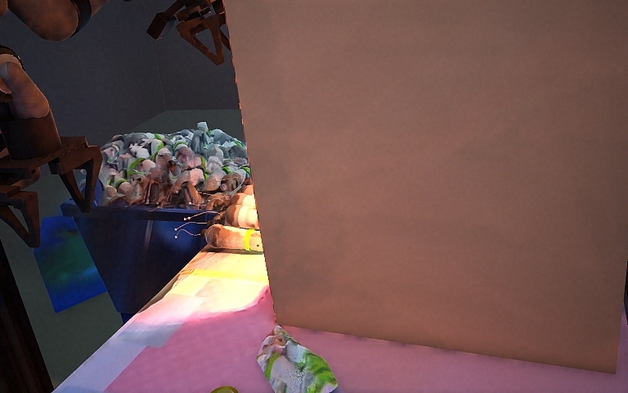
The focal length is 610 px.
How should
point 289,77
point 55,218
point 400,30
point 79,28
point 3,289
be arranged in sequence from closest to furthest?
point 400,30 → point 289,77 → point 79,28 → point 3,289 → point 55,218

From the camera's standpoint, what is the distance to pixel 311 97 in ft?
1.989

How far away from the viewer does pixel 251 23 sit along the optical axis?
0.598m

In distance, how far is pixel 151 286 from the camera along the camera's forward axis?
1.370 metres

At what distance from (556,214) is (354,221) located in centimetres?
20.0

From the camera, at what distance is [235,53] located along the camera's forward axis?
61.8 centimetres

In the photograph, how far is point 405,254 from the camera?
64.0cm

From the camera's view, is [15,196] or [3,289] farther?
[3,289]

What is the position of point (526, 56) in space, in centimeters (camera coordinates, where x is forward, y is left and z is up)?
(51.5, -18.0, 11.9)

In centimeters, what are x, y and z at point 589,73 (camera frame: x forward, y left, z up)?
(50.2, -22.8, 10.2)

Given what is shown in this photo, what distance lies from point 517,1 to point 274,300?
1.403ft

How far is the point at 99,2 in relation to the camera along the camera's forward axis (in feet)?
3.812

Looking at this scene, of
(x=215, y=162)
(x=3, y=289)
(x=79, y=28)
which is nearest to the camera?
(x=79, y=28)

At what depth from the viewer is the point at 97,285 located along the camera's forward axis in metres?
2.311

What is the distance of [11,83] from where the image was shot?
24.68 inches

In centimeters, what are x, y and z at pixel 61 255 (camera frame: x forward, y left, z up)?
(219.6, 91.0, -21.4)

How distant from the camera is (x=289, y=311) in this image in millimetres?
733

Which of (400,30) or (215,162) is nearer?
(400,30)

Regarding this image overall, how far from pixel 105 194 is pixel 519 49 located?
100.2 centimetres

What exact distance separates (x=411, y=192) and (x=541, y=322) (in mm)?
186

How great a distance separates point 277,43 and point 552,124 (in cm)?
26.7

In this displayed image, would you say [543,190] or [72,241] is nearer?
[543,190]

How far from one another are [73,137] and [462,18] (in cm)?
47.9
